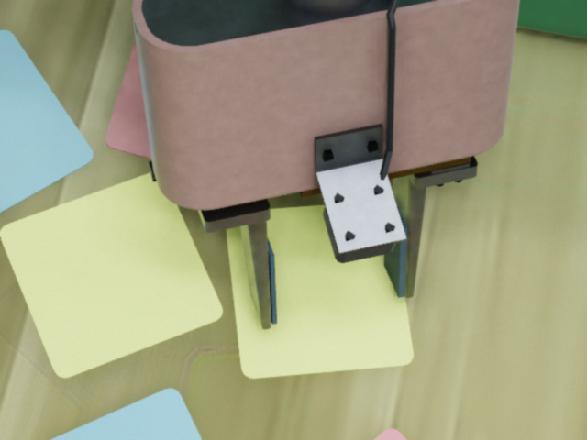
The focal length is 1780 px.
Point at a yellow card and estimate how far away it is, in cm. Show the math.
Location: (138, 283)
Endpoints: (27, 305), (193, 241)
Span in pixels = √((193 - 27)² + (305 - 241)²) = 178 px
True span ≈ 7.8 cm
Distance = focal length × true span / span in pixels = 1780 × 7.8 / 178 = 78.0 cm
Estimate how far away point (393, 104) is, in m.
0.674
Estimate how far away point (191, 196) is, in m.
0.691
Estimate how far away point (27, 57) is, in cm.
81.7
